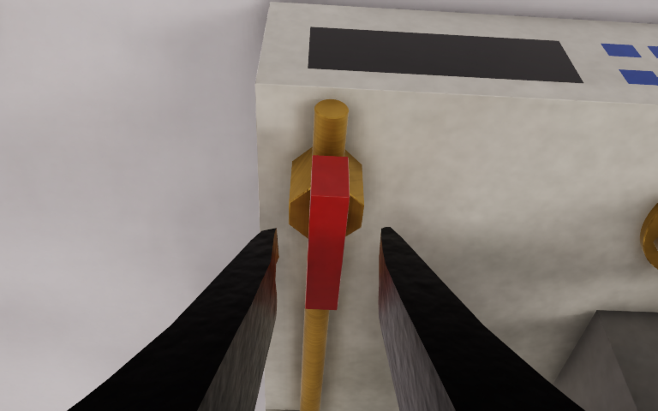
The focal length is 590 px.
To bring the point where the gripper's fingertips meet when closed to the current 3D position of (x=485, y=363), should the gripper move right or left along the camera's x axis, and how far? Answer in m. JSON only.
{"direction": "right", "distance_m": 0.025}

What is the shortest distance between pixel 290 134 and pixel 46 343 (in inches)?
8.35

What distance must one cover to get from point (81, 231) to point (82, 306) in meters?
0.05

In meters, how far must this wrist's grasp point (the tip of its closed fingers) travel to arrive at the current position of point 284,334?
0.08

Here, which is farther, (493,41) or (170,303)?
(170,303)

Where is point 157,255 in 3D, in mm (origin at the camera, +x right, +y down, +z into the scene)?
(-72, 21, 245)

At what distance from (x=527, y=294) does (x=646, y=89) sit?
73 millimetres

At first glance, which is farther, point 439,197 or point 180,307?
point 180,307

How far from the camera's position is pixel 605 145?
14.8 centimetres

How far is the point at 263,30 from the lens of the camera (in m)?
0.18

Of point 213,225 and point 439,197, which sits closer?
point 439,197

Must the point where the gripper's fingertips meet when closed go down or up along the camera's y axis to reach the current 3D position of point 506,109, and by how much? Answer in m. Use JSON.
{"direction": "up", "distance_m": 0.031}

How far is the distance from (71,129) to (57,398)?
0.633 ft

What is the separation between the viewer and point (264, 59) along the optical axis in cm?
14.4

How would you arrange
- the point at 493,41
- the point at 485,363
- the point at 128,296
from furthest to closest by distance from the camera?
the point at 128,296 → the point at 493,41 → the point at 485,363

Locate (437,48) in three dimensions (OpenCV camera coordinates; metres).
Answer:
(0.028, -0.041, 0.153)

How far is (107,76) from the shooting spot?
0.616 ft

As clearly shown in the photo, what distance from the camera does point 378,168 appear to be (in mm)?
153

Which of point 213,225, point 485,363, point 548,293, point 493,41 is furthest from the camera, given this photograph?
point 213,225

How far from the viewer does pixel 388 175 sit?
0.15 m

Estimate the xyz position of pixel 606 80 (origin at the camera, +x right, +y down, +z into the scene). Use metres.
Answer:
(0.069, -0.031, 0.146)

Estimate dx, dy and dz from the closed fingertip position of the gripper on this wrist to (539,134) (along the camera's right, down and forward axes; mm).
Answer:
(52, -26, 8)

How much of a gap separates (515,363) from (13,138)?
0.608ft

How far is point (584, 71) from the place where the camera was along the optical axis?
5.86 inches

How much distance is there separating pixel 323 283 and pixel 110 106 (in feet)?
0.34

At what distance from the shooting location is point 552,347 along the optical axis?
20.8 cm

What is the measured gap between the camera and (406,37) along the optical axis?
0.16 metres
